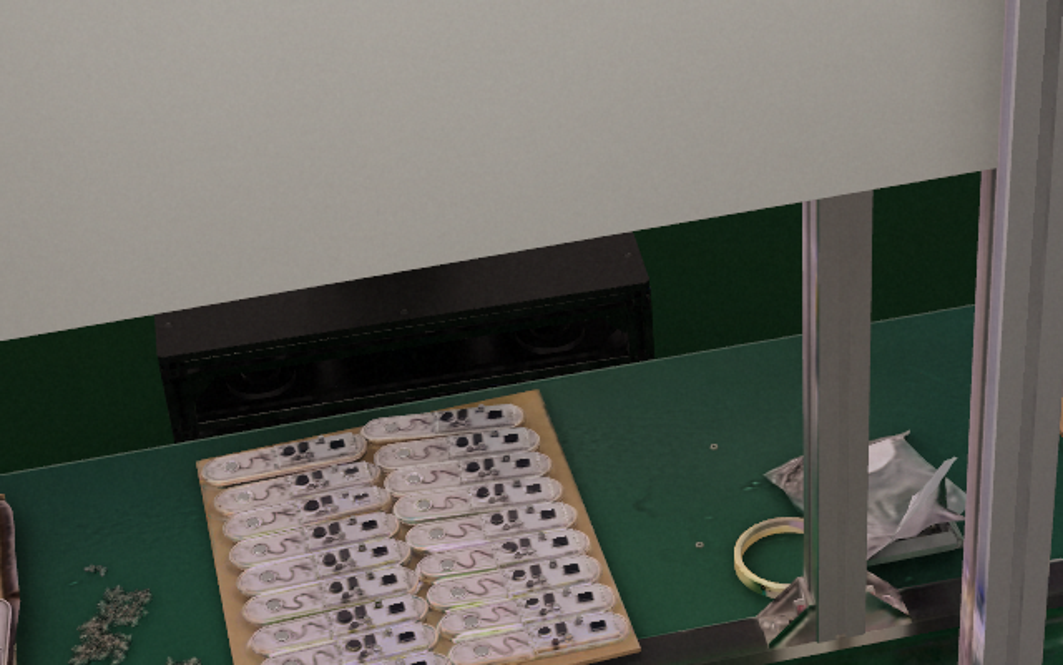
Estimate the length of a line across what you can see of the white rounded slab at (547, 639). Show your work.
Physical size ≈ 14.5 cm
Edge pixels: (450, 659), (629, 623)
Size in pixels = √((629 − 450)² + (659 − 623)²) = 183 px
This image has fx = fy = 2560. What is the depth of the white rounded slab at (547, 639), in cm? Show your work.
Distance = focal length × physical size / size in pixels = 2560 × 14.5 / 183 = 202.8 cm
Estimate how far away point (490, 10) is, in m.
1.24
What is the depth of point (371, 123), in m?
1.26
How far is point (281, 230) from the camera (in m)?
1.28
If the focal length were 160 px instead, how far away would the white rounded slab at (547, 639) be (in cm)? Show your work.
Distance = focal length × physical size / size in pixels = 160 × 14.5 / 183 = 12.7 cm
